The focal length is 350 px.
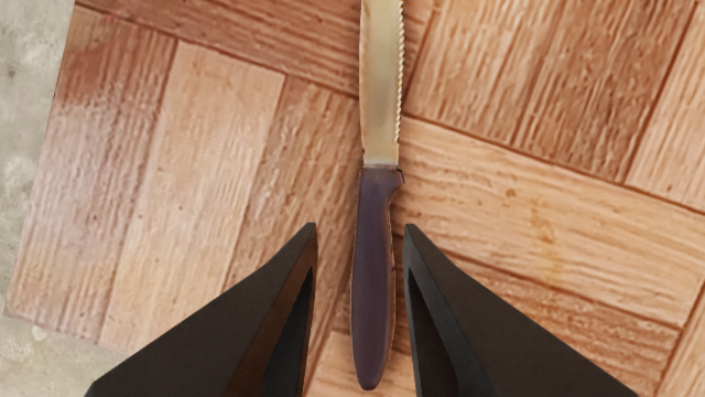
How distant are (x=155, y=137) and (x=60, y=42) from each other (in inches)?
51.87

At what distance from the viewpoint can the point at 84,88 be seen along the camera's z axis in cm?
15.3

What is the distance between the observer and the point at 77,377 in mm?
1189

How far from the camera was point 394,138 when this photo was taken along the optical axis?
0.15 metres

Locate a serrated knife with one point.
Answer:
(373, 55)

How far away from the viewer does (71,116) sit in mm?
154

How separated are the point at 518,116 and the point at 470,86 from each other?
0.02m

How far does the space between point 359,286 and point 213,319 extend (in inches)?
3.61

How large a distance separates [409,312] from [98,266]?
143 mm

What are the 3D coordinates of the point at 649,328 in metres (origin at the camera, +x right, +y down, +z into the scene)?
(0.132, 0.057, 0.156)

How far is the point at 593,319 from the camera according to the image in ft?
0.51

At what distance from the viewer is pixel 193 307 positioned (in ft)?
0.53

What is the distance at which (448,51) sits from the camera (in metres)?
0.15

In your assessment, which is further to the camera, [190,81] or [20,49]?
[20,49]

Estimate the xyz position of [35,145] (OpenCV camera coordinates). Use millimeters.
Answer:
(-1008, -170, 1119)

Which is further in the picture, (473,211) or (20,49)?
(20,49)

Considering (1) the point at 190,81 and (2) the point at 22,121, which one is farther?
(2) the point at 22,121

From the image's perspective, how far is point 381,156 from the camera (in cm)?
14.7
